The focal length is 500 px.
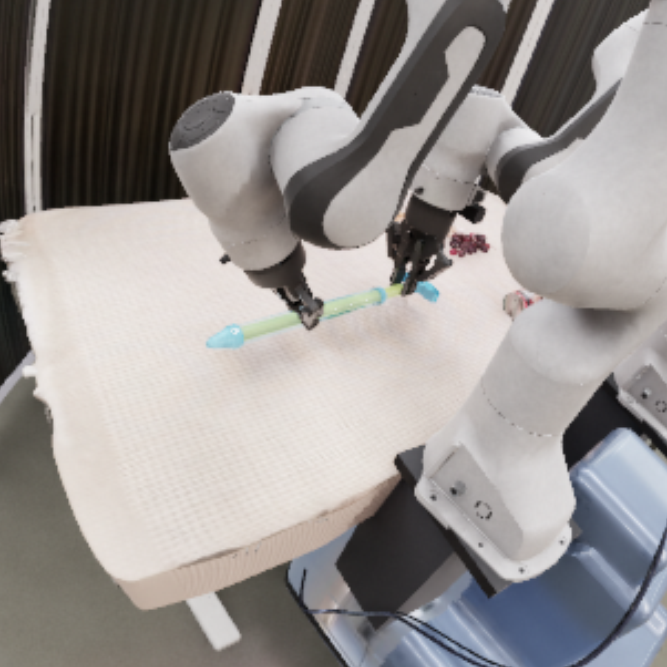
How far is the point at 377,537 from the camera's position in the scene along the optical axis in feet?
2.218

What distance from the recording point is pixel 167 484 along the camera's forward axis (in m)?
0.493

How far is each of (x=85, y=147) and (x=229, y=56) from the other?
0.446m

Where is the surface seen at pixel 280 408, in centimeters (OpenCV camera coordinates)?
(-6.6, 9.3, 61.7)

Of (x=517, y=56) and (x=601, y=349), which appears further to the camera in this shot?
(x=517, y=56)

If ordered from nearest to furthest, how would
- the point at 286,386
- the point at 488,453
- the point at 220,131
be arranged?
the point at 220,131 < the point at 488,453 < the point at 286,386

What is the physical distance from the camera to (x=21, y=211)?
3.738 ft

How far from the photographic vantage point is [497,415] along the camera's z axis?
1.573ft

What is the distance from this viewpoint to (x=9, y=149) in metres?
1.000

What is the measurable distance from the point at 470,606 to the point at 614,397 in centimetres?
46.9

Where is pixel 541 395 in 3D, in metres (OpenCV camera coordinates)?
(0.195, 0.057, 0.439)

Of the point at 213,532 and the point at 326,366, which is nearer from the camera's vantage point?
the point at 213,532

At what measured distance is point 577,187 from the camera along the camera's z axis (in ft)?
1.041

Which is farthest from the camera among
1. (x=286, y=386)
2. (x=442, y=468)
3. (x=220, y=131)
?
(x=286, y=386)

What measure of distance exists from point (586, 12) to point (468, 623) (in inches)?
70.84

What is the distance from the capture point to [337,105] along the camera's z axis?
1.402 feet

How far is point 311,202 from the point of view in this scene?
380mm

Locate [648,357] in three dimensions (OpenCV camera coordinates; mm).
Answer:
(561, 36, 774)

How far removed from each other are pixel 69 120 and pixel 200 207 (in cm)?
95.7

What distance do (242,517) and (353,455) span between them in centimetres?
16.1

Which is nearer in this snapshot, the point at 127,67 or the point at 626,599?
the point at 626,599

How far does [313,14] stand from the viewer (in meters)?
1.315

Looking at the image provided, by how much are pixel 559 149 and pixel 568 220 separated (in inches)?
11.81
